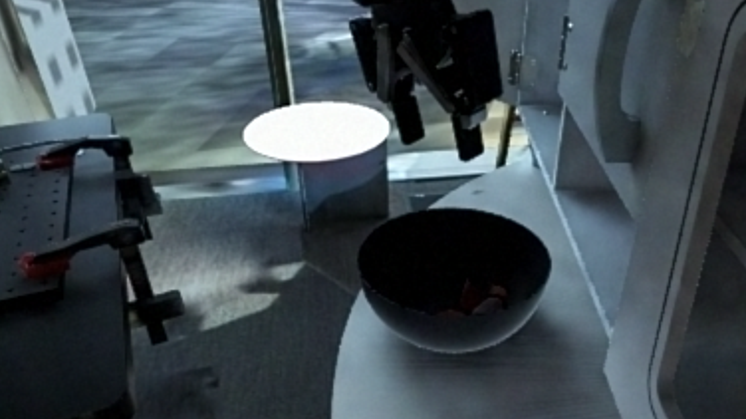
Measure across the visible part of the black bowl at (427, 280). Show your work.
Physical size ≈ 16.9 cm
Edges: (357, 270), (545, 289)
Apparent size = sqrt((545 - 357)^2 + (289 - 270)^2) = 189 px
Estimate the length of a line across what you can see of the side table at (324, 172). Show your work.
Physical size ≈ 41.1 cm
Edges: (310, 103), (334, 222)
Apparent size = sqrt((334 - 310)^2 + (222 - 103)^2) = 121 px
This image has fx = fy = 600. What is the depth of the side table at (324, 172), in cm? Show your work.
Depth = focal length * physical size / apparent size = 600 * 41.1 / 121 = 203.8 cm
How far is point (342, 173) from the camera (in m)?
2.025
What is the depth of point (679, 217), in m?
0.290
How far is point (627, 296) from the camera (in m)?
0.362
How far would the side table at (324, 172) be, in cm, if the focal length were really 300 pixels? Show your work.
Depth = focal length * physical size / apparent size = 300 * 41.1 / 121 = 101.9 cm
